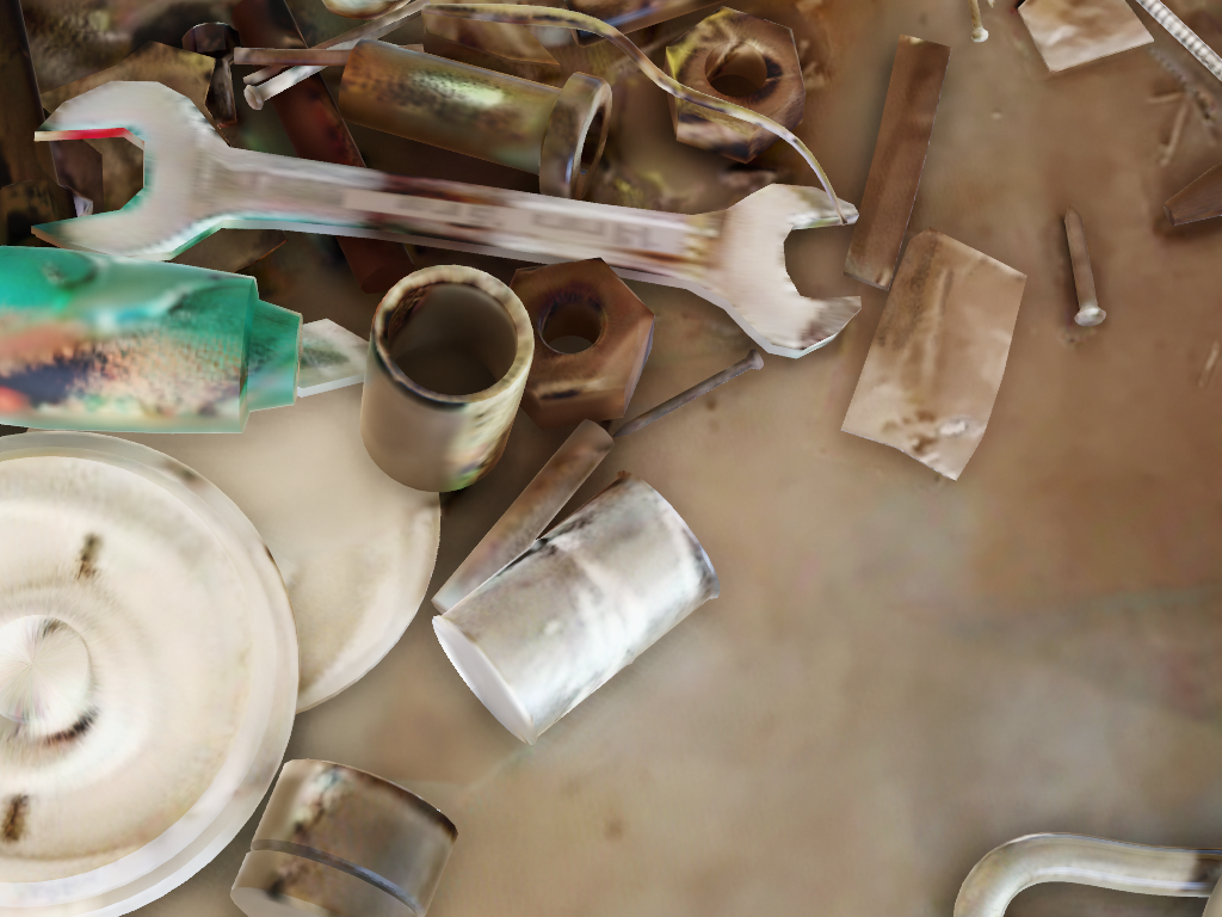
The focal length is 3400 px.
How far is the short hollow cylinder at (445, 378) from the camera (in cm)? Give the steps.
Real span ≈ 2.9 cm
Edges: (365, 366), (523, 390)
Span in pixels = √((523 − 365)² + (390 − 366)²) = 160 px
Distance = focal length × real span / span in pixels = 3400 × 2.9 / 160 = 61.6 cm
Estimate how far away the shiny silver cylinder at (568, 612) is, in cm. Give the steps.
Real span ≈ 4.9 cm
Edges: (472, 690), (683, 520)
Span in pixels = √((683 − 472)² + (690 − 520)²) = 271 px
Distance = focal length × real span / span in pixels = 3400 × 4.9 / 271 = 61.5 cm
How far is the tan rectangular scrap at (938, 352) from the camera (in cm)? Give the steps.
Real span ≈ 2.5 cm
Edges: (875, 330), (1002, 375)
Span in pixels = √((1002 − 875)² + (375 − 330)²) = 135 px
Distance = focal length × real span / span in pixels = 3400 × 2.5 / 135 = 63.0 cm
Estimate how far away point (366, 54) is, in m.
0.647
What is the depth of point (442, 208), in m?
0.636
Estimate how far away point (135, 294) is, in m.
0.605
